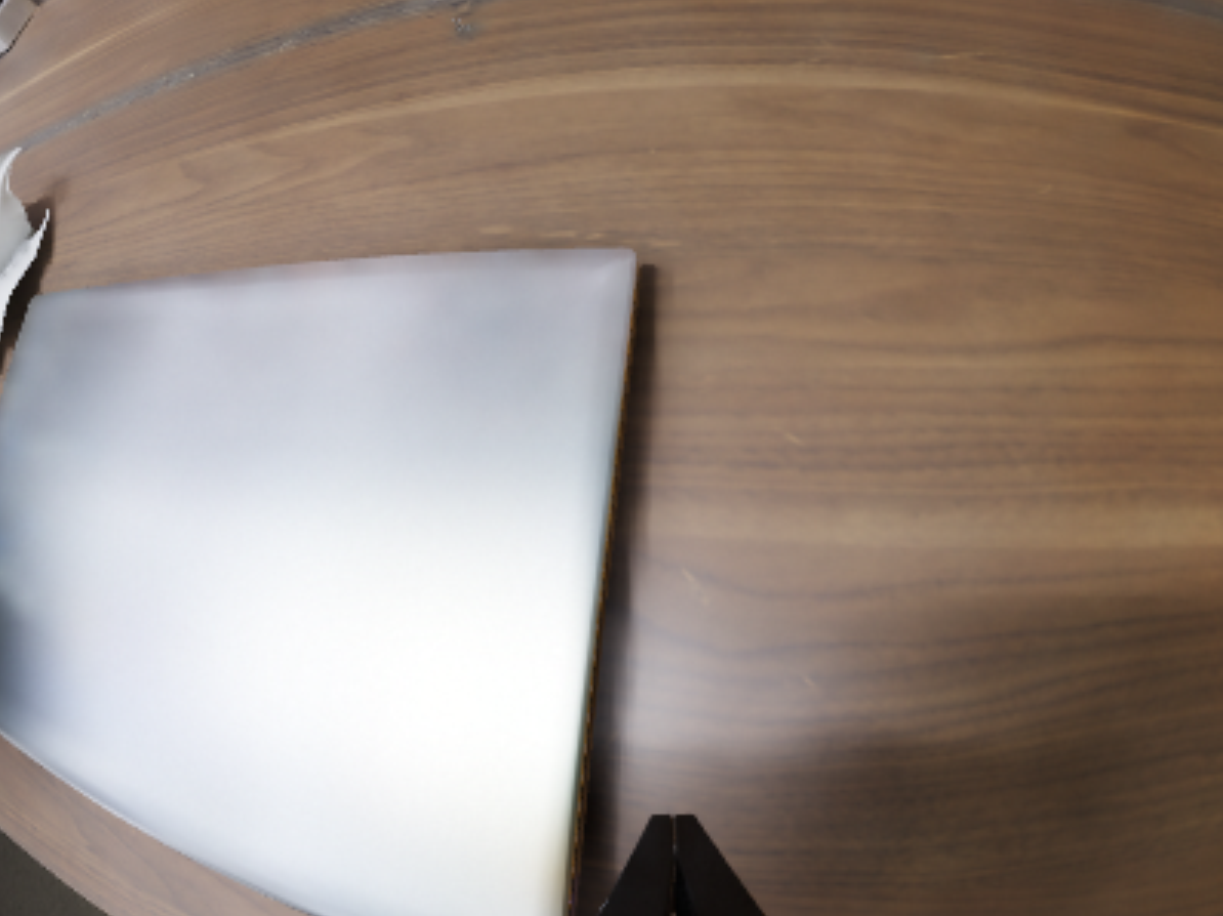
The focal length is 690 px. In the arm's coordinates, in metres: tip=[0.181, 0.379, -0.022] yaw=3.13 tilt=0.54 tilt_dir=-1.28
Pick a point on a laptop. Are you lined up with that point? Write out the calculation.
Laptop: pixel (308, 567)
Spot straight below the gripper: (701, 765)
Offset right in the image ~ -0.125 m
Offset up in the image ~ 0.057 m
Image right, in the arm's axes = (cos(yaw), sin(yaw)) = (cos(3.13), sin(3.13)) = (-1.000, 0.012)
Image up, in the arm's axes = (-sin(yaw), cos(yaw)) = (-0.012, -1.000)
Move = offset right * image right + offset up * image up = -0.125 * (-1.000, 0.012) + 0.057 * (-0.012, -1.000) = (0.124, -0.059) m
Goal = tip + move = (0.181, 0.379) + (0.124, -0.059) = (0.305, 0.320) m
Distance to move = sqrt(0.124**2 + (-0.059)**2) = 0.137 m
Lined up (within 0.02 m)? 0.137 >= 0.02, so no
